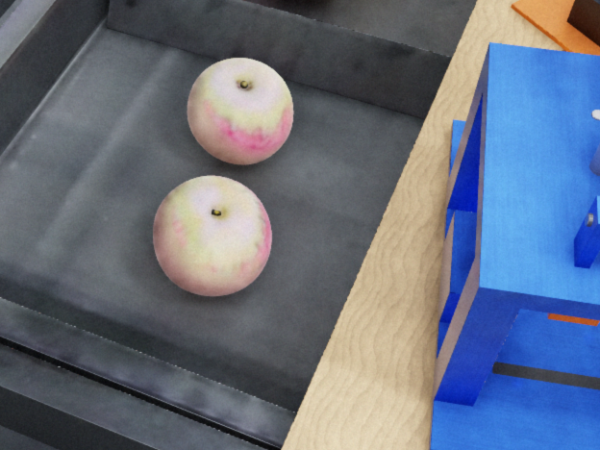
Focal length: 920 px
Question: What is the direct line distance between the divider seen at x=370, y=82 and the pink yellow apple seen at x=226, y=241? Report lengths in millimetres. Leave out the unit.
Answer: 240

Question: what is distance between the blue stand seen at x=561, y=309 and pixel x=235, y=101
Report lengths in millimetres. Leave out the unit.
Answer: 332

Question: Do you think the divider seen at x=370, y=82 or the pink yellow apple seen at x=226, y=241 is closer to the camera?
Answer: pink yellow apple

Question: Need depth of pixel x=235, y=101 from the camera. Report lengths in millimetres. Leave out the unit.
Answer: 685

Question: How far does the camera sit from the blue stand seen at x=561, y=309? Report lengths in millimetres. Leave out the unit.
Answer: 430

